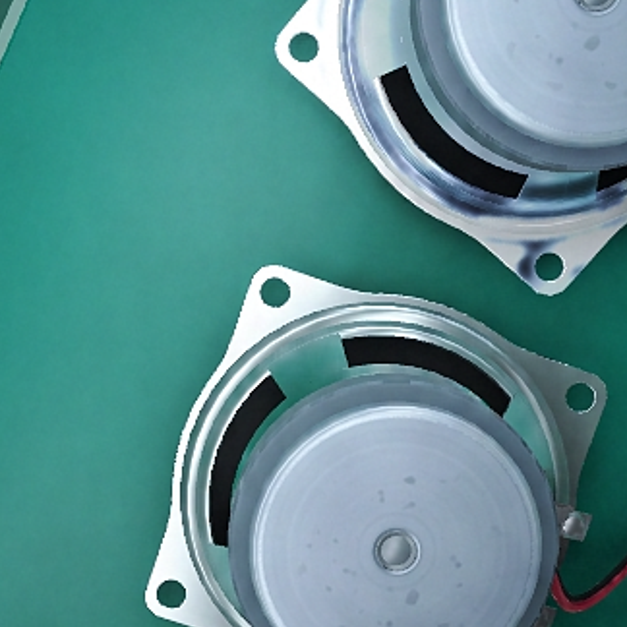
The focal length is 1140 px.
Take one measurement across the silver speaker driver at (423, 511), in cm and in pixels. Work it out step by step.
True size ≈ 6.3 cm
Edges: (185, 422), (561, 564)
Size in the image = sqrt((561 - 185)^2 + (564 - 422)^2) = 402 px
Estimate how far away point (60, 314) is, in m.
0.187
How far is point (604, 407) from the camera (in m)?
0.190
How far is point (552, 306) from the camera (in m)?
0.188
